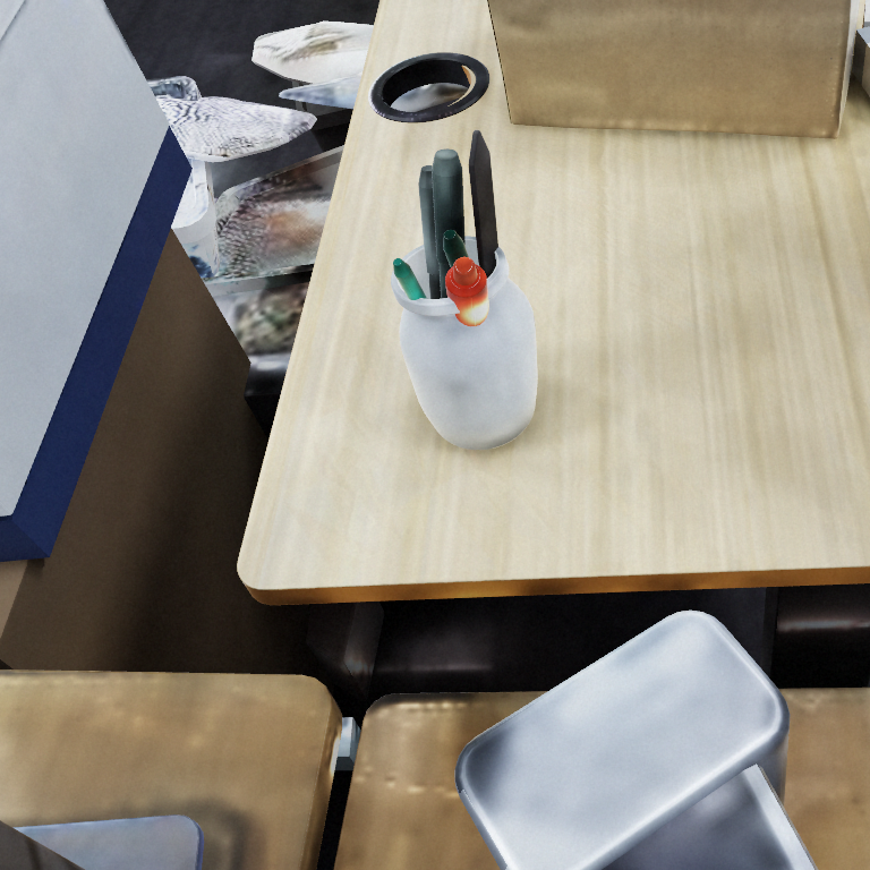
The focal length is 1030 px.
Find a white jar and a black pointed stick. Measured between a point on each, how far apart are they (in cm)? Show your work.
White jar: pixel (480, 412), depth ≈ 53.1 cm
Black pointed stick: pixel (487, 223), depth ≈ 49.2 cm
Gap in the image plane ≈ 9.0 cm
Depth gap = 53.1 − 49.2 = 3.9 cm
Distance = √(gap in the image plane² + depth gap²) = √(9.0² + 3.9²) = 9.8 cm
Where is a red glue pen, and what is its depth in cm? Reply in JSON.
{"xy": [465, 299], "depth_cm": 47.9}
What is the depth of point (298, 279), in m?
1.370
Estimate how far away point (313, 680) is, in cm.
60.7
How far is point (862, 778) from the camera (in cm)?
55.6
